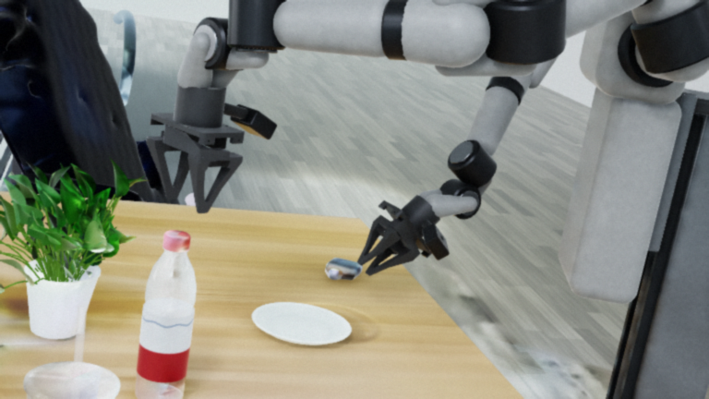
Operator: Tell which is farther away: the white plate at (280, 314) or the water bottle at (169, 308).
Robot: the white plate
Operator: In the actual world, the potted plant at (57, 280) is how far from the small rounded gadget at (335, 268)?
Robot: approx. 1.9 feet
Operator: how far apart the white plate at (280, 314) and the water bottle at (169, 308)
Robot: approx. 1.3 feet
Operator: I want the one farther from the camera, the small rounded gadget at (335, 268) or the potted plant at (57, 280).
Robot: the small rounded gadget
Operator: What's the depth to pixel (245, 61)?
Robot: approx. 3.6 feet
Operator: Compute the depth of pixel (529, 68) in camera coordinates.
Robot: approx. 3.4 feet
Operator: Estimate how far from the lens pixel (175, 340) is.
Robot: approx. 4.0 feet
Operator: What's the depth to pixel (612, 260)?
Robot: approx. 4.4 feet
